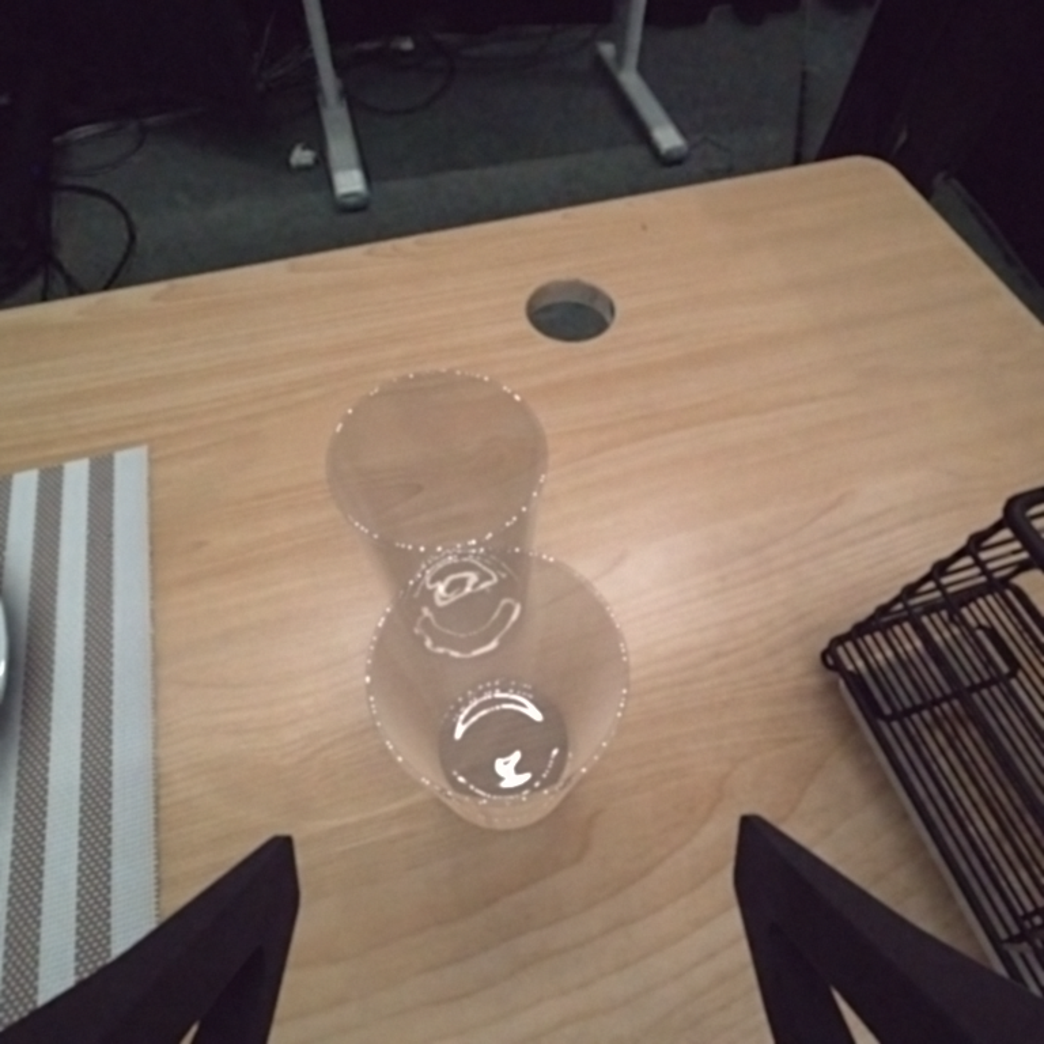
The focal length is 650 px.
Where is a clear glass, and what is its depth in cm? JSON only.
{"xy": [509, 733], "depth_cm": 24.4}
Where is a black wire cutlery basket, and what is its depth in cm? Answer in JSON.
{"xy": [993, 643], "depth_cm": 23.8}
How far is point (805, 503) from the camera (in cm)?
30.4
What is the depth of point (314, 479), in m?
0.307
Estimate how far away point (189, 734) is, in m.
0.250
